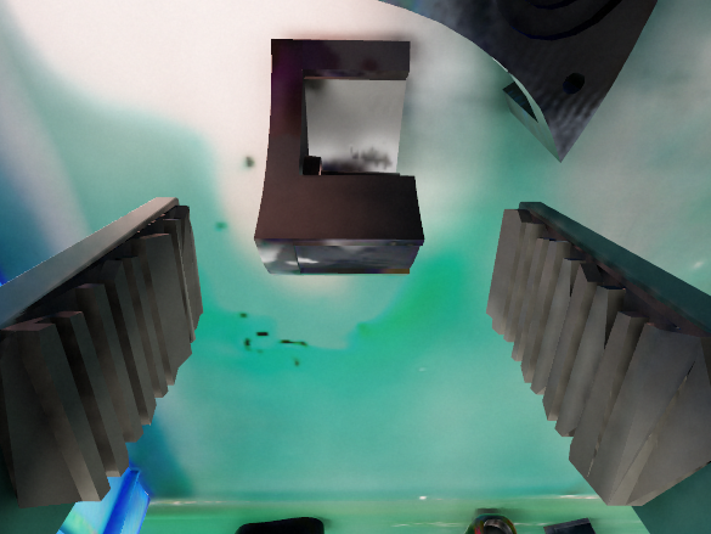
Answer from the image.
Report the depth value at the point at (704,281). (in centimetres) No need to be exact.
19 centimetres

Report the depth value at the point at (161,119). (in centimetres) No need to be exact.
14 centimetres

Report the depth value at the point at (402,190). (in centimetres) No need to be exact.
11 centimetres

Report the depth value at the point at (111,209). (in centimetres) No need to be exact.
16 centimetres

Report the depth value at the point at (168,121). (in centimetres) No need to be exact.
14 centimetres

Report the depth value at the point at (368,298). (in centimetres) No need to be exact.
19 centimetres

